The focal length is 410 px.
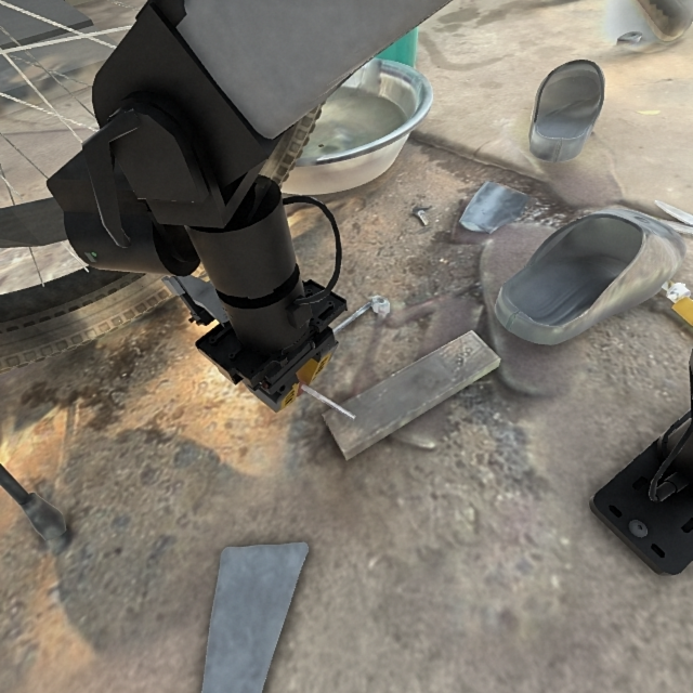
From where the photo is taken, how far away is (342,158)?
0.546 meters

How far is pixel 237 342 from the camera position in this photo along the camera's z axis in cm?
30.2

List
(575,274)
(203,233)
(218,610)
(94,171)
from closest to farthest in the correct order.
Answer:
(94,171), (203,233), (218,610), (575,274)

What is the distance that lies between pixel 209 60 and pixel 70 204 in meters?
0.140

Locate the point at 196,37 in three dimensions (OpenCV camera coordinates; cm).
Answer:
(-5.1, -10.4, 13.7)

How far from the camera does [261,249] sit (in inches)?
8.81

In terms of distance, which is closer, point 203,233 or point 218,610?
point 203,233

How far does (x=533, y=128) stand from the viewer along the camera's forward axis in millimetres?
622

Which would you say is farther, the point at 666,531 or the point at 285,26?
the point at 666,531

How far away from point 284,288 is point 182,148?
0.117m

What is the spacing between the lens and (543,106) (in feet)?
2.337

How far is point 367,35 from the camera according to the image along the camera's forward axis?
0.133 m

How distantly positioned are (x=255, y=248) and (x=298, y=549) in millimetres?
249

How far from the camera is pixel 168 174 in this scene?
6.45 inches

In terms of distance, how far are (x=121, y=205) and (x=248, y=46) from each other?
12.6 centimetres

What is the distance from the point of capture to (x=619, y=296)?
16.69 inches

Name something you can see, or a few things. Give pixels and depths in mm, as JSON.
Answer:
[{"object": "grey flat sharpening stone", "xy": [403, 392], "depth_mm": 413}, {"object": "grey sandal", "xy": [574, 106], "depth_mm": 689}]

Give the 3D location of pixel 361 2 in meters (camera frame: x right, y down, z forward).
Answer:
(0.005, -0.107, 0.126)
